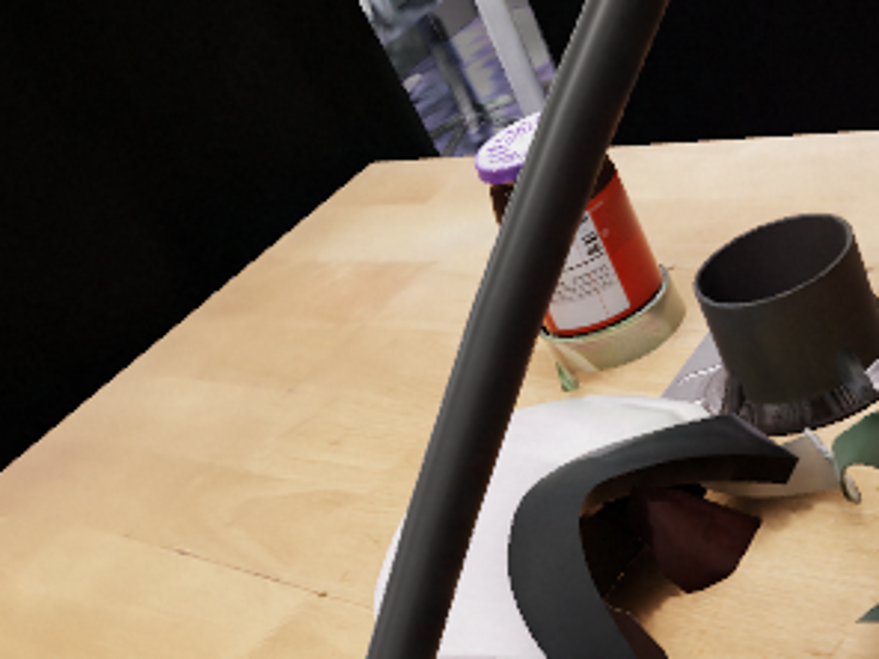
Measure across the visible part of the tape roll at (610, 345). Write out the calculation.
Real span ~ 8.1 cm
Opposite edges: (554, 362), (682, 294)
Span in pixels = sqrt((682 - 554)**2 + (362 - 294)**2) = 145 px
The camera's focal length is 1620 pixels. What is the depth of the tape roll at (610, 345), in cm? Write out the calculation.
Distance from the camera = focal length * real span / span in pixels = 1620 * 8.1 / 145 = 90.5 cm
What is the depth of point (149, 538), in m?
1.008
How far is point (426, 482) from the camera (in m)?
0.100
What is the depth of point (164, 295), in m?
1.338
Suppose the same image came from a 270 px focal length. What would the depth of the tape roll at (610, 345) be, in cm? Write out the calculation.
Distance from the camera = focal length * real span / span in pixels = 270 * 8.1 / 145 = 15.1 cm
